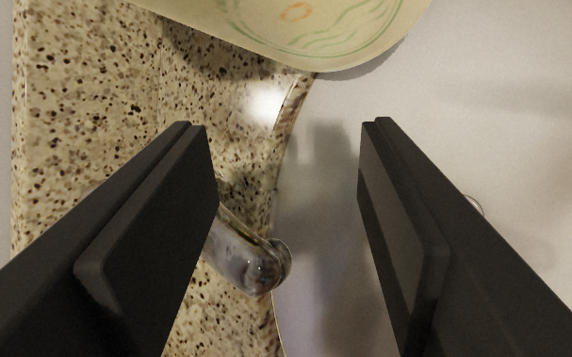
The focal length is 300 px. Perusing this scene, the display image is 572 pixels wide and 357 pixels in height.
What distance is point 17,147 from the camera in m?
0.24

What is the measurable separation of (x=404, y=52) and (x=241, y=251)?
0.751ft

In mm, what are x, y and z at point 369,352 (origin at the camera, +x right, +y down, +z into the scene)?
(98, 188, 337)

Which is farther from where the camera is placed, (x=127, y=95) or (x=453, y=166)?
(x=453, y=166)

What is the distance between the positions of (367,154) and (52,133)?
0.27 m

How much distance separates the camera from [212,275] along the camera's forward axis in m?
0.31

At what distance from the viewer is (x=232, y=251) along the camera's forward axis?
0.17 metres

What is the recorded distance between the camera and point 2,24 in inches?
9.00

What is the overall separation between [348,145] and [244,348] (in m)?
0.22

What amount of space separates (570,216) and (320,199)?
0.789ft

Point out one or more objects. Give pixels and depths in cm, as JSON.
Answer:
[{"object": "chrome tap", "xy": [251, 253], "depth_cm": 15.9}]

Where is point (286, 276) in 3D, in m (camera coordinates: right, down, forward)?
(0.004, 0.051, 0.169)

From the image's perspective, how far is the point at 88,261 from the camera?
37 mm

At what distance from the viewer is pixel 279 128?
254mm

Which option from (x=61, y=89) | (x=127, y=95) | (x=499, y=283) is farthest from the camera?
(x=127, y=95)

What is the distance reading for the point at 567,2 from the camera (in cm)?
18.4

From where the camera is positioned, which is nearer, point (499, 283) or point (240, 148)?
point (499, 283)

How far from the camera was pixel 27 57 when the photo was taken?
0.23m
